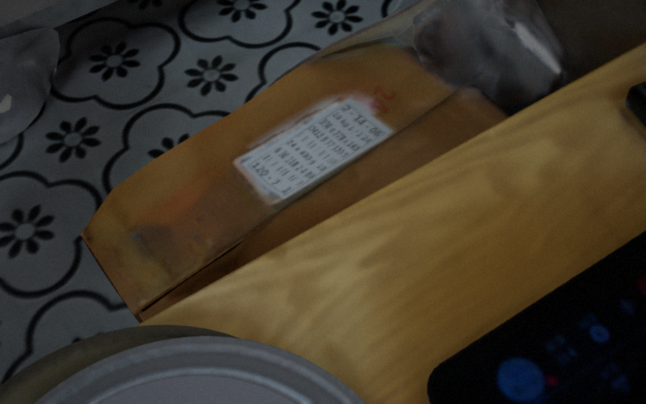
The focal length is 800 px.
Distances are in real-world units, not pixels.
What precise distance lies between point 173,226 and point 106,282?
69.8 cm

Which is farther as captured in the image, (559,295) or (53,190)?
(53,190)

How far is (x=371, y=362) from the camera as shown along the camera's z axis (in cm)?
45.3

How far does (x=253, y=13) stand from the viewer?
1.721 metres

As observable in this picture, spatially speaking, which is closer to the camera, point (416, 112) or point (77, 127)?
point (416, 112)

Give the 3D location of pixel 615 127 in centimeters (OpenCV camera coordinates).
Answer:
(19.6, -5.0, 53.9)

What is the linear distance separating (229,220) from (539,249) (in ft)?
1.003

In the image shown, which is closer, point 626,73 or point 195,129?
point 626,73

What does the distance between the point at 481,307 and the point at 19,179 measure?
48.27 inches

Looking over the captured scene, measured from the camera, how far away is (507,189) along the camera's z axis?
51.6cm

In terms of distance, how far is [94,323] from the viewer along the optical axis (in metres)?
1.319

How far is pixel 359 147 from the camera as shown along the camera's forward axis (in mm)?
735

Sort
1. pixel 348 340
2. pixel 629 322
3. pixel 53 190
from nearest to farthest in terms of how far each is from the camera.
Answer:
pixel 629 322 < pixel 348 340 < pixel 53 190

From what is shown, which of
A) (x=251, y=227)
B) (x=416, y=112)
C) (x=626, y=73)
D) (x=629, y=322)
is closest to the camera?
(x=629, y=322)

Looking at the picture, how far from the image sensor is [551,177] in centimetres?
51.9

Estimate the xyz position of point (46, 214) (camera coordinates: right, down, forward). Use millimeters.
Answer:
(-499, 23, 1449)

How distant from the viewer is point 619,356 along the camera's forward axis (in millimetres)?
403

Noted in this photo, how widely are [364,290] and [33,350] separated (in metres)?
0.973

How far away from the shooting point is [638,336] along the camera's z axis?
0.408 meters

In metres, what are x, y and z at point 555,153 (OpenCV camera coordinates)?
(0.153, -0.032, 0.530)

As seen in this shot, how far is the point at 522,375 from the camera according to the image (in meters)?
0.400

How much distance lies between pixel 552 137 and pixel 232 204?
0.301 metres

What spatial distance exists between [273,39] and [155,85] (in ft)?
0.861
